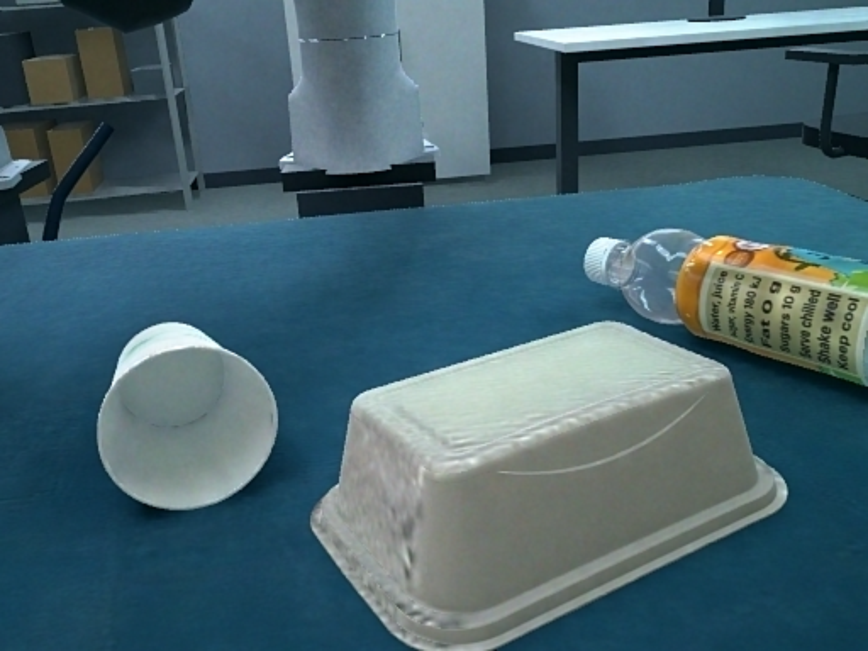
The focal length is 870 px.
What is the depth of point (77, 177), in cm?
107.6
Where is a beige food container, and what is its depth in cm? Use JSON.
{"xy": [555, 475], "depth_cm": 30.3}
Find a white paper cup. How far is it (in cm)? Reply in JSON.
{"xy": [161, 451], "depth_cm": 41.6}
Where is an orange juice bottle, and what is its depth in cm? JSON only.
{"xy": [672, 277], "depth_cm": 49.3}
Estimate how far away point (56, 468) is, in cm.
41.5
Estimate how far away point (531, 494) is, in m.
0.299
